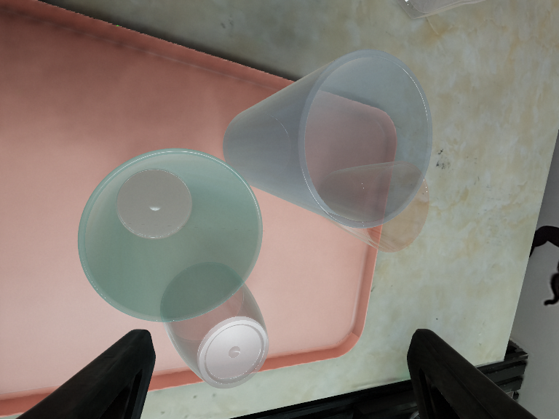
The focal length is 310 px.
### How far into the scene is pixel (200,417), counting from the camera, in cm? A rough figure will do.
I'd estimate 29 cm.

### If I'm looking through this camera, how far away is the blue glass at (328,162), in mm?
237 mm from the camera.

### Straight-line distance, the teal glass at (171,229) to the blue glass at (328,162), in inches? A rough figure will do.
Around 5 in, point to point.

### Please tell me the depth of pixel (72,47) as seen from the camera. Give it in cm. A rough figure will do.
Depth: 20 cm.

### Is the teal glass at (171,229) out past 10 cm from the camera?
Yes

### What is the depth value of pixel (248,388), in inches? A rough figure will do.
Approximately 12 in.

